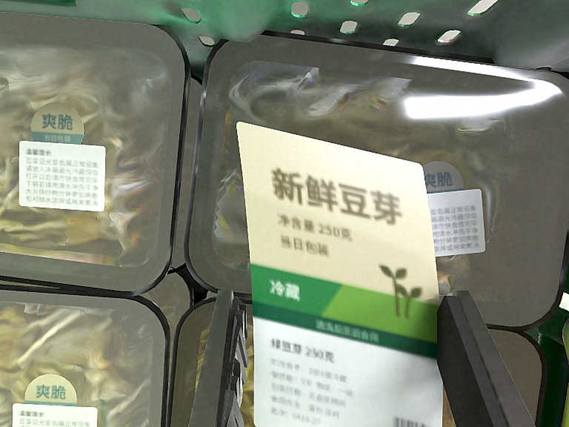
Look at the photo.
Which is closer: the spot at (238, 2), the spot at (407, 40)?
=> spot at (238, 2)
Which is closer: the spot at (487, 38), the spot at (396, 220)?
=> spot at (396, 220)
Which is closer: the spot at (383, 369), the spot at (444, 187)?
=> spot at (383, 369)
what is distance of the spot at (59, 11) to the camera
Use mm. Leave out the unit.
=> 171
